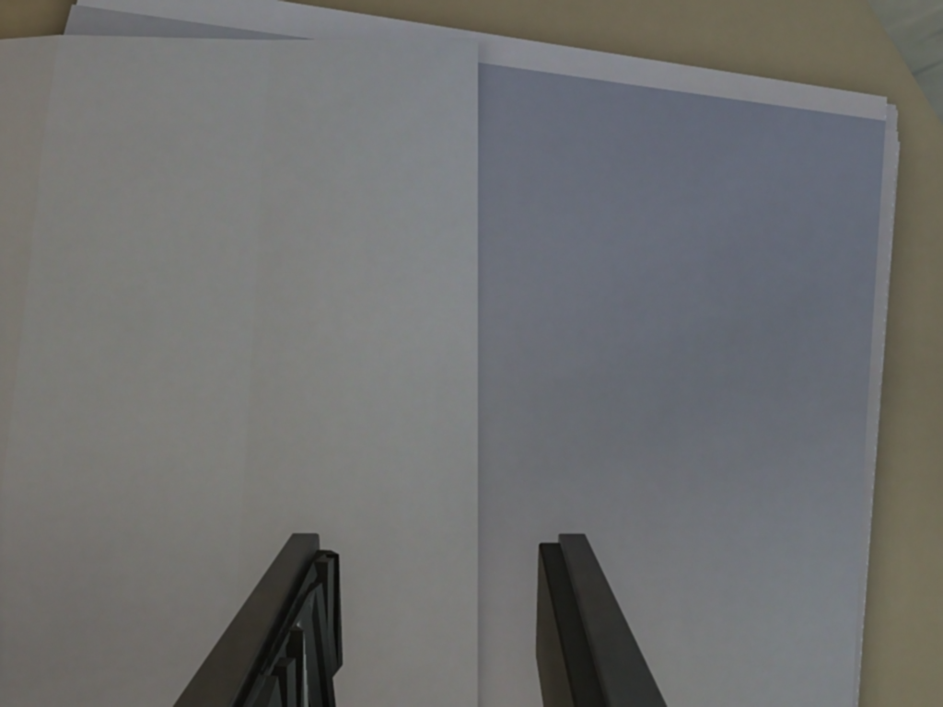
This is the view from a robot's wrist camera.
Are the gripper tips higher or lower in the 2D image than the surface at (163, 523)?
Lower.
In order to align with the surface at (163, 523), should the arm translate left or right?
Left.
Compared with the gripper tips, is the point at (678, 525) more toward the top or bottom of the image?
Top.
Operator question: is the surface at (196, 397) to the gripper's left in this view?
Yes.
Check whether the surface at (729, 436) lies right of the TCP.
Yes.
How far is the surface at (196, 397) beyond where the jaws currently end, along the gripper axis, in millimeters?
52 mm.
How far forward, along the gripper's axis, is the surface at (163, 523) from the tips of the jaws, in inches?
1.6 in.
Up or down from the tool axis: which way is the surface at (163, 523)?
Down.
